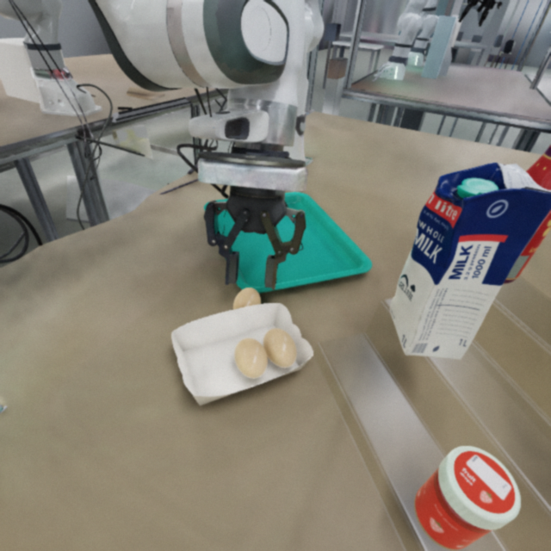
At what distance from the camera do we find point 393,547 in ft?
1.05

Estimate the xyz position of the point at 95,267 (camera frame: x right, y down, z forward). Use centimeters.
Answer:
(-32.4, -1.5, 60.9)

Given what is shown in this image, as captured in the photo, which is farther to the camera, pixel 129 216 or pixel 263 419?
pixel 129 216

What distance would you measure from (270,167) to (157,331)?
298mm

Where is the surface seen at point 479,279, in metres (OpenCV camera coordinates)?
(0.198, 0.004, 0.329)

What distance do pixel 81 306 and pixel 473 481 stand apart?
543 millimetres

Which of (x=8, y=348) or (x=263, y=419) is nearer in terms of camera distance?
(x=263, y=419)

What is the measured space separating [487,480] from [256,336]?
12.62 inches

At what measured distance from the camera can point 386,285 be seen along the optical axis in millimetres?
628

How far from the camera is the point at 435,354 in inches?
15.07

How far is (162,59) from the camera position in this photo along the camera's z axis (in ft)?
1.09

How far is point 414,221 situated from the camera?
0.83 meters

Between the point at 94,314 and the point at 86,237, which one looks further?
the point at 86,237

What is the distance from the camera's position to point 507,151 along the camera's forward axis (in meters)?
1.34

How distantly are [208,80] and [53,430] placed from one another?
1.356 ft

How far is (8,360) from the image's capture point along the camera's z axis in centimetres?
44.9

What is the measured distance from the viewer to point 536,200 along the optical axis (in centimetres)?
27.9

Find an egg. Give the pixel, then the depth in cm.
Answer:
[246, 361], 42.8 cm

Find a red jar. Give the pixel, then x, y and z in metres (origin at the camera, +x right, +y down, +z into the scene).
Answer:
(434,509), at (0.134, 0.197, 0.285)
